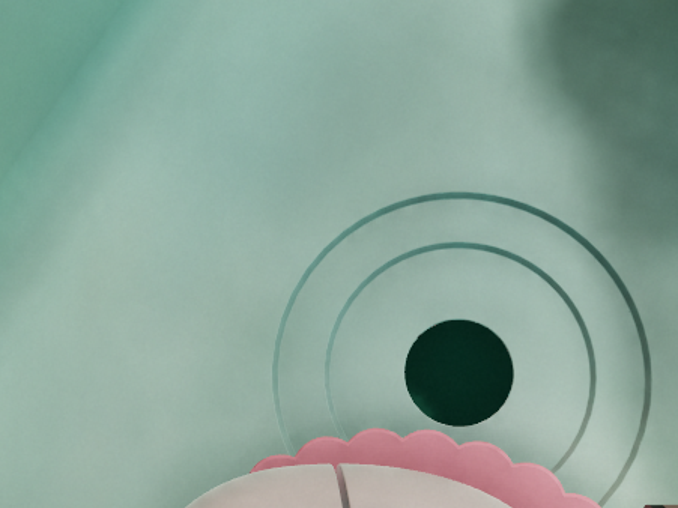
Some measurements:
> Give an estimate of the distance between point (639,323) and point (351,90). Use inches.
About 2.5 in apart.
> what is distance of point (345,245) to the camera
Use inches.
Roughly 7.9 in.
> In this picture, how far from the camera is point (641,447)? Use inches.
That's 7.4 in.
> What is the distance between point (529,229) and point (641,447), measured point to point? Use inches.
It's about 1.6 in.
